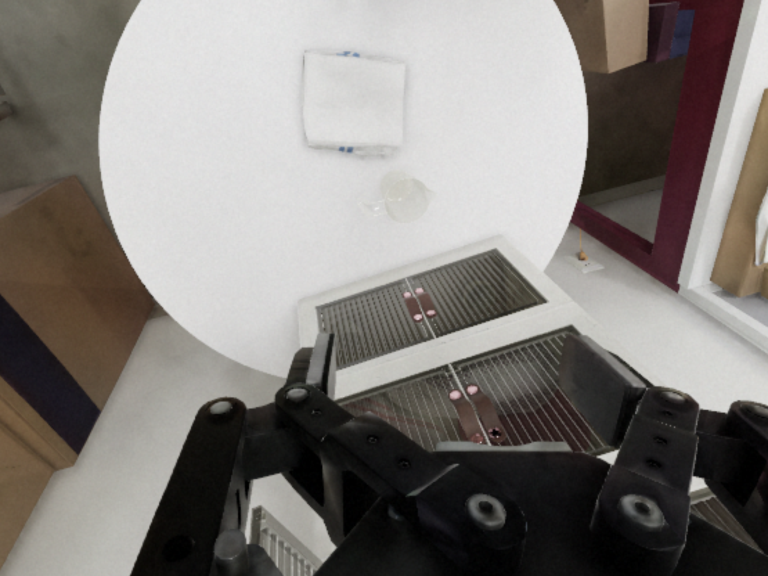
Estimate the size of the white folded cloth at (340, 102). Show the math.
Physical span ≈ 16.8 cm
Opposite edges: (301, 100), (402, 106)
Apparent span = √((402 − 301)² + (106 − 100)²) = 101 px
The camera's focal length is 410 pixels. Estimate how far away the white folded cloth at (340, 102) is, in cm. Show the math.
Distance = focal length × physical span / apparent span = 410 × 16.8 / 101 = 68.2 cm
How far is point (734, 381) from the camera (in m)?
0.882
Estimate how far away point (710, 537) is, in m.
0.073
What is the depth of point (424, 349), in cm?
66.5
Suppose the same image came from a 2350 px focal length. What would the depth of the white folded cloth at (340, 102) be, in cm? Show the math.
Distance = focal length × physical span / apparent span = 2350 × 16.8 / 101 = 390.9 cm
